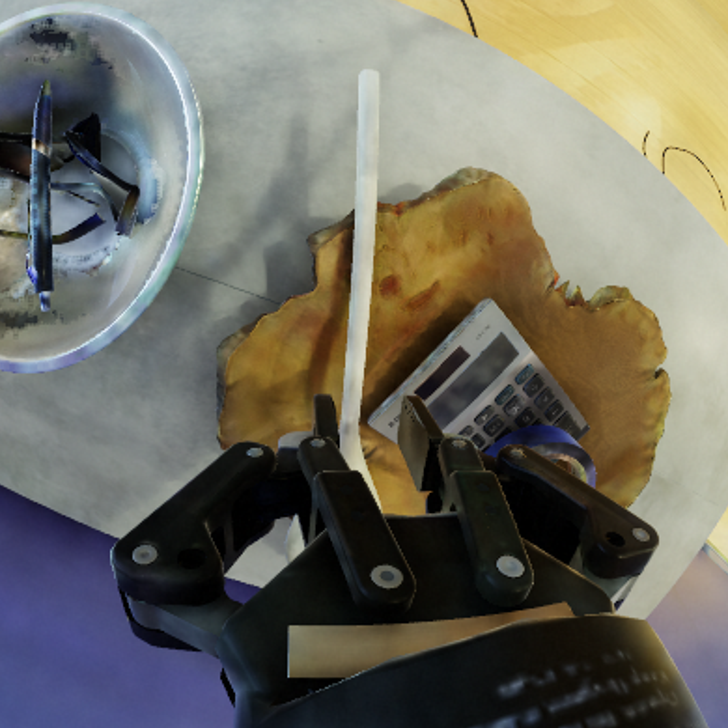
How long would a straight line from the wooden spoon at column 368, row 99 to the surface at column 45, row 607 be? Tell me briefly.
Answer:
~36.4 cm
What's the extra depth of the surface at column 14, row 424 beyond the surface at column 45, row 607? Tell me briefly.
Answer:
It's 4.4 cm deeper.
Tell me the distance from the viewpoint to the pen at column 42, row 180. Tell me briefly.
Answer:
The camera is 16.2 cm from the pen at column 42, row 180.
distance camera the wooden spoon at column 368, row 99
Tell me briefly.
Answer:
Roughly 16.7 cm from the viewpoint.
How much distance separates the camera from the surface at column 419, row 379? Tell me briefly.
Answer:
That's 23.3 cm.
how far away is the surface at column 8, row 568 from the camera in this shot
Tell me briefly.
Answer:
Estimated at 20.7 cm.
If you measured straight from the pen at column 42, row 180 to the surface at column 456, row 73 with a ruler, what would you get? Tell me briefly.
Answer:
It's about 25.4 cm.
